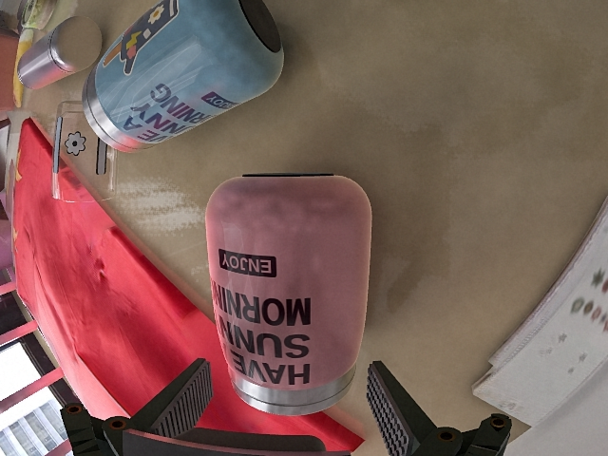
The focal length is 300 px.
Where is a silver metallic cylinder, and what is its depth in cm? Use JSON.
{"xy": [74, 49], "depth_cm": 20.4}
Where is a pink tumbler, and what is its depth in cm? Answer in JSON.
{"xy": [269, 311], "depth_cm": 11.8}
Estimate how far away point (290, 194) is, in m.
0.113
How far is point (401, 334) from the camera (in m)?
0.187
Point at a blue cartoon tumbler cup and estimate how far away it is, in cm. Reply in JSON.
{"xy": [129, 104], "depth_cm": 13.6}
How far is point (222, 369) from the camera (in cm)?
22.3
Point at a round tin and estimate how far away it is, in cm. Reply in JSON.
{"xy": [38, 19], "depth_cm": 26.2}
